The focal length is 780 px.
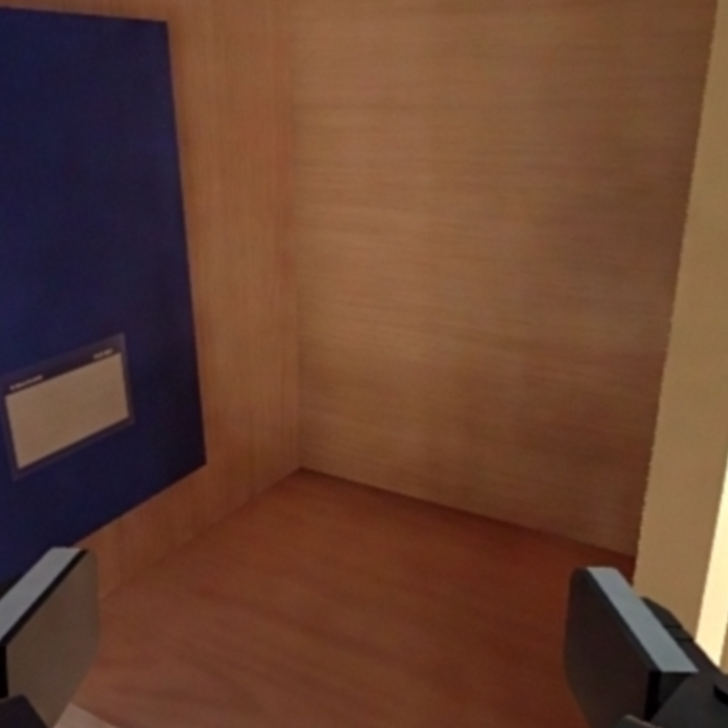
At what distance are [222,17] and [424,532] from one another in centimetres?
44.6

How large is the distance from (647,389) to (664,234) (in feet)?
0.384

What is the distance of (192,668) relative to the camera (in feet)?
1.665

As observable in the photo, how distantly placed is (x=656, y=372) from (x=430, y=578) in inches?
9.22

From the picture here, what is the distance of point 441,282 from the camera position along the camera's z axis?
66.3 centimetres

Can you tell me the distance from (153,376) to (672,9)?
0.425m

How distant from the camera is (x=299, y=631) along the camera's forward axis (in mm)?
546

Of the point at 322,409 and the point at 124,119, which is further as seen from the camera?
the point at 322,409

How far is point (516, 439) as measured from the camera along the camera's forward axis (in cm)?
66.7

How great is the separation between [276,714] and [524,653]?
0.567 ft

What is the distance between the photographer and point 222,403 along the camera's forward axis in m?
0.669

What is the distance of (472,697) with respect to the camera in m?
0.485

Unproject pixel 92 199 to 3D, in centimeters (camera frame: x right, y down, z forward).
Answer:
(-16.3, -9.9, 47.0)

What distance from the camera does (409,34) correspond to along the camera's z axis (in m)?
0.620

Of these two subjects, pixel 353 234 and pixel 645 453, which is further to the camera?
pixel 353 234

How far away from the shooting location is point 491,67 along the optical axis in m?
0.595

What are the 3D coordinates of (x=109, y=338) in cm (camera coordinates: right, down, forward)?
(-16.3, -1.6, 49.8)

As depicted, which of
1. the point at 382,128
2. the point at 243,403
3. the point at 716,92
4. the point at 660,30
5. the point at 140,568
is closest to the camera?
the point at 716,92

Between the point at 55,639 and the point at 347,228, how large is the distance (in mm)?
599

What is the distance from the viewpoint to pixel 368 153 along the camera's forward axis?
26.19 inches

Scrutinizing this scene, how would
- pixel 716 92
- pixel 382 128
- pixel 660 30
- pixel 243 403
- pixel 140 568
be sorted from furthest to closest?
1. pixel 243 403
2. pixel 382 128
3. pixel 140 568
4. pixel 660 30
5. pixel 716 92

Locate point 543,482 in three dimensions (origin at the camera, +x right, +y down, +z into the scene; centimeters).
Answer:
(15.3, 10.2, 66.5)

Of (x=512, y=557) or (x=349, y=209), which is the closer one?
(x=512, y=557)
